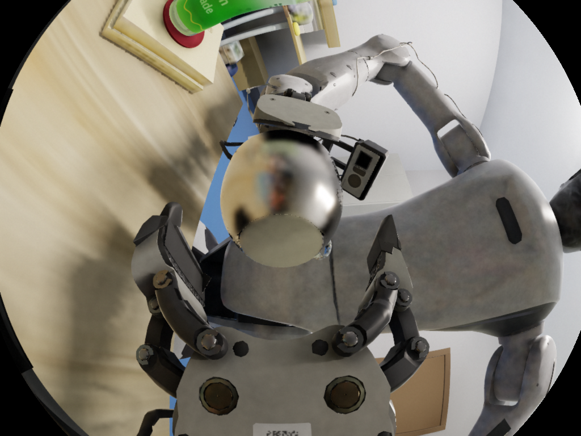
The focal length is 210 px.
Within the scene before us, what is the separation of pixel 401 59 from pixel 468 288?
457mm

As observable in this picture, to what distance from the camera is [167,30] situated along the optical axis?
156 millimetres

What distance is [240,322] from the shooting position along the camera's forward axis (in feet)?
1.17

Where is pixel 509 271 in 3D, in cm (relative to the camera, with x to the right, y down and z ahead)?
(27.0, 6.6, 16.0)

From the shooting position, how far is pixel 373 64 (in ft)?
1.12

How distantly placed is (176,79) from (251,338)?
325 millimetres

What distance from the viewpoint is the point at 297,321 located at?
0.894 ft

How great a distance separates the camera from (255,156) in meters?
0.11

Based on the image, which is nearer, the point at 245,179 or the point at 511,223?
the point at 245,179

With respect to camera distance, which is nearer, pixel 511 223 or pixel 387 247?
pixel 387 247

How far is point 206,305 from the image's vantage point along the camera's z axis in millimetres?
603

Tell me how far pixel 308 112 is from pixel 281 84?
185 mm

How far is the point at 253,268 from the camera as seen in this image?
318 millimetres

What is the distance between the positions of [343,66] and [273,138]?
30.7 centimetres

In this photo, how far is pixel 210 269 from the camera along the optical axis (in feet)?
2.19

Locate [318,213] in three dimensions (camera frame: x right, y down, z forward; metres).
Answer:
(0.013, -0.002, 0.103)

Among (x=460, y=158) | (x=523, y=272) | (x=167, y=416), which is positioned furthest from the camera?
(x=460, y=158)

